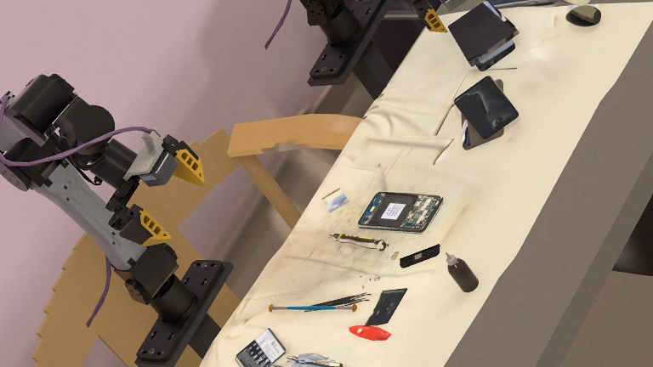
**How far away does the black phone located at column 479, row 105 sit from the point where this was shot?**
2.72m

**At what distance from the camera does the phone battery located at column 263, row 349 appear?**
2.62m

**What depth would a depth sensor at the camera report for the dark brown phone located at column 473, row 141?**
2.68m

